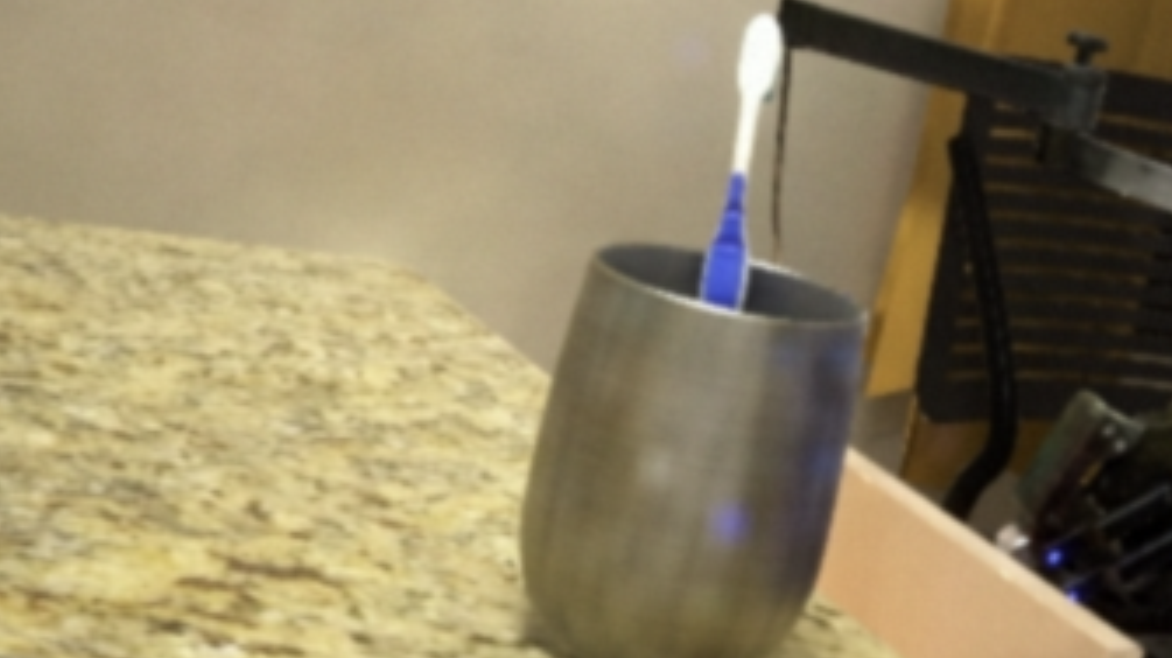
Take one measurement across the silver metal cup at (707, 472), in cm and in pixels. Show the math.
Real span ≈ 8.5 cm
Opposite edges: (539, 431), (836, 505)
Span in the image = √((836 - 539)² + (505 - 431)²) = 306 px
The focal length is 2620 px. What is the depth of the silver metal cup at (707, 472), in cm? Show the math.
Distance = focal length × real span / span in the image = 2620 × 8.5 / 306 = 72.8 cm
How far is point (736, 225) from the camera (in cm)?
75.8
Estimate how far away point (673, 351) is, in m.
0.695
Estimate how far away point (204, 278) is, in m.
1.054
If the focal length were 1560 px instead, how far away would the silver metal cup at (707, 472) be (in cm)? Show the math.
Distance = focal length × real span / span in the image = 1560 × 8.5 / 306 = 43.3 cm
